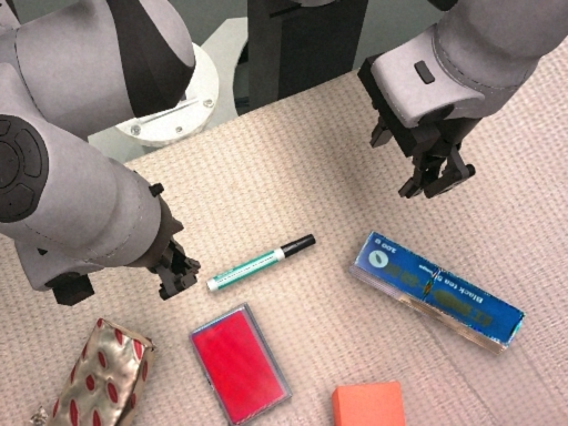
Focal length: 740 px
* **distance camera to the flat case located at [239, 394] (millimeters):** 871
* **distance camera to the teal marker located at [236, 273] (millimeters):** 917
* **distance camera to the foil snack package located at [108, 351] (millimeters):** 855
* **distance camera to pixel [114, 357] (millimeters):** 853
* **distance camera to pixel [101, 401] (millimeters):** 838
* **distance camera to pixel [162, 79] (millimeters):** 539
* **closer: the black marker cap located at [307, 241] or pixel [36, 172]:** pixel [36, 172]
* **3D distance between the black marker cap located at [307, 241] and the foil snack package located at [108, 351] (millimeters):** 275
